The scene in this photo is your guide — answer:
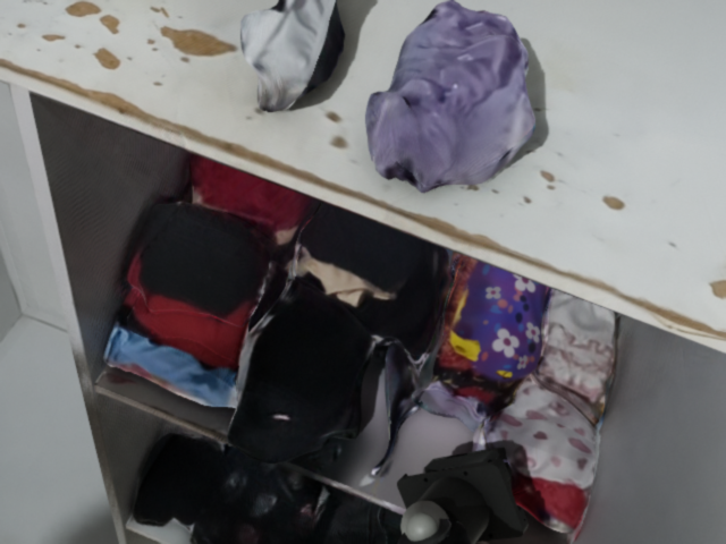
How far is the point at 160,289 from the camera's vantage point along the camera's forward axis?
2.408 feet

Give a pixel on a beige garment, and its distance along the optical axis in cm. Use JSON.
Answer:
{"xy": [305, 260], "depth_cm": 82.7}

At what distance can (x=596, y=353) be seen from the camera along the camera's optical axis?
80.2 cm

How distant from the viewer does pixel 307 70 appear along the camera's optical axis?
0.47 meters

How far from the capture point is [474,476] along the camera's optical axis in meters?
0.66

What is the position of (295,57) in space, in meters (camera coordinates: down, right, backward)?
(-0.126, -0.039, -0.468)

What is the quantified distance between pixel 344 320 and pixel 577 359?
0.776ft

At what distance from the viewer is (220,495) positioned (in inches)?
44.33

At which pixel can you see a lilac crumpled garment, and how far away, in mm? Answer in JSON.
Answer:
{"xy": [467, 102], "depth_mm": 482}

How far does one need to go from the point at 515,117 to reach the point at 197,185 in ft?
1.38

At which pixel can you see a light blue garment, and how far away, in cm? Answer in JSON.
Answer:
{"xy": [178, 362], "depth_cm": 77.9}

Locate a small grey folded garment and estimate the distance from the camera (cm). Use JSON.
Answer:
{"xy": [314, 41], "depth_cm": 48.0}

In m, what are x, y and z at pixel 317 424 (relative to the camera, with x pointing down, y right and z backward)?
(0.143, -0.043, -0.752)

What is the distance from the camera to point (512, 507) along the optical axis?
652mm

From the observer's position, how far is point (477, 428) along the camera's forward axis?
0.82 metres

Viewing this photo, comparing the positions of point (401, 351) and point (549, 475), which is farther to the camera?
point (401, 351)

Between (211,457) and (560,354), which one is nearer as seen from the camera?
(560,354)

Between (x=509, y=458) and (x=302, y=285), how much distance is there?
0.879ft

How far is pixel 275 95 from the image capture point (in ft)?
1.58

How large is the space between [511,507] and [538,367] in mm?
200

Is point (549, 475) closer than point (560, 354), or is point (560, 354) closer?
point (549, 475)
